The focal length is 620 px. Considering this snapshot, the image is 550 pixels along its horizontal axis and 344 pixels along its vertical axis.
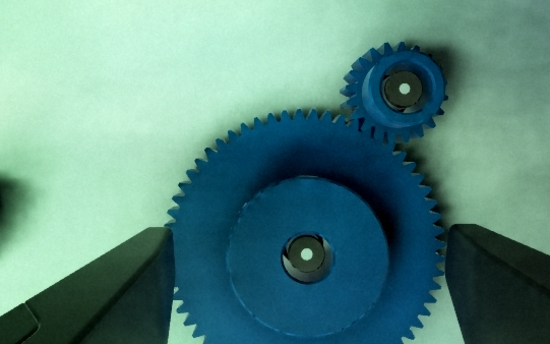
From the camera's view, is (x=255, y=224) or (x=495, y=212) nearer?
(x=255, y=224)

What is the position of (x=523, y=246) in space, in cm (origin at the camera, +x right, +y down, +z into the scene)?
(3.6, 1.1, 9.3)

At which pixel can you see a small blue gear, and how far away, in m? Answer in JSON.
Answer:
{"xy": [363, 101], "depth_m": 0.136}

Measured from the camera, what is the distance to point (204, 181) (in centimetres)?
13.7

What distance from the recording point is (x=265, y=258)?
0.419 feet

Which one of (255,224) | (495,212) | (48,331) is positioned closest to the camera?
(48,331)

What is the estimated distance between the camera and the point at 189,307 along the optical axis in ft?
0.452

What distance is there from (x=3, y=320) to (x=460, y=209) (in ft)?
0.358

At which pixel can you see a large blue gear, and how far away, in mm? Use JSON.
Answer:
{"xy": [353, 204], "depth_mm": 128}

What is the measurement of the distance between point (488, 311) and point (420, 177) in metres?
0.051

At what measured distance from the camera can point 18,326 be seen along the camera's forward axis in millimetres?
67

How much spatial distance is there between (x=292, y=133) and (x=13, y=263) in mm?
73

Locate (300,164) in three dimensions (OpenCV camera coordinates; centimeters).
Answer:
(0.6, -0.2, 13.8)

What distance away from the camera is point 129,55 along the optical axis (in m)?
0.146

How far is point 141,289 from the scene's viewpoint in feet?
0.276

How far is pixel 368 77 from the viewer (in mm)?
129

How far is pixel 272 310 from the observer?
12.8 cm

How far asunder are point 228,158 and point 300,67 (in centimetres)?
2.9
